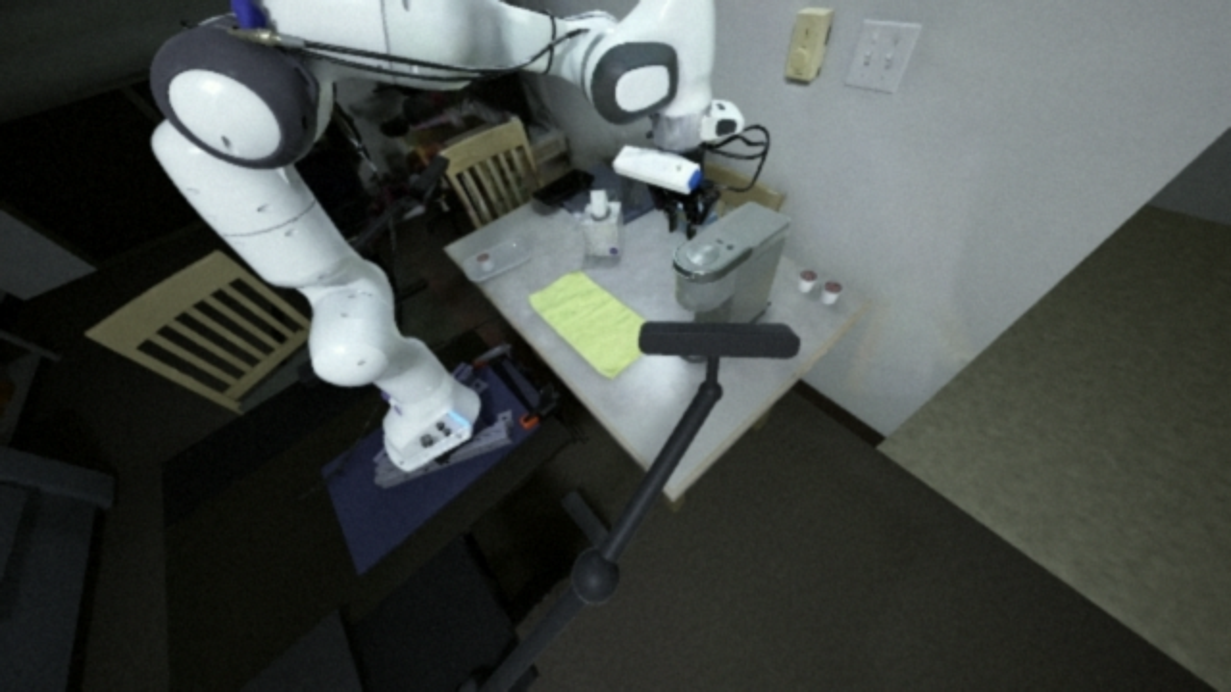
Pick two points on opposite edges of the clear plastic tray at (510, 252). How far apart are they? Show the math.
Physical size ~ 23.4 cm
Edges: (465, 273), (528, 246)
Size in the image = sqrt((528 - 465)**2 + (273 - 246)**2) = 69 px
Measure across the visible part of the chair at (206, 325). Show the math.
Physical size ~ 45.6 cm
Edges: (178, 382), (238, 263)
Size in the image = sqrt((238 - 178)**2 + (382 - 263)**2) = 133 px
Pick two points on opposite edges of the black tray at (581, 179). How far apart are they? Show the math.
Physical size ~ 23.2 cm
Edges: (541, 201), (590, 173)
Size in the image = sqrt((590 - 541)**2 + (201 - 173)**2) = 56 px
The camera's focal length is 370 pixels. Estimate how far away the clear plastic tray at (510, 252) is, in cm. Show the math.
Depth = focal length * physical size / size in the image = 370 * 23.4 / 69 = 125.5 cm
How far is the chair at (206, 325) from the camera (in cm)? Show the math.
Depth = focal length * physical size / size in the image = 370 * 45.6 / 133 = 126.9 cm
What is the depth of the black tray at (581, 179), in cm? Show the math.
Depth = focal length * physical size / size in the image = 370 * 23.2 / 56 = 153.3 cm
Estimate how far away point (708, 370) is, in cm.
43.3
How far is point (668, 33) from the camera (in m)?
0.432
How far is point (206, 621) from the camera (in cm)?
73.6
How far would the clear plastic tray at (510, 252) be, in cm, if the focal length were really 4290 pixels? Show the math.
Depth = focal length * physical size / size in the image = 4290 * 23.4 / 69 = 1454.9 cm
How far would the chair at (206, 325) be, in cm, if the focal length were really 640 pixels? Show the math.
Depth = focal length * physical size / size in the image = 640 * 45.6 / 133 = 219.4 cm
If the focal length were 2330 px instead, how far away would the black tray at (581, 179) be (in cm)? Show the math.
Depth = focal length * physical size / size in the image = 2330 * 23.2 / 56 = 965.3 cm
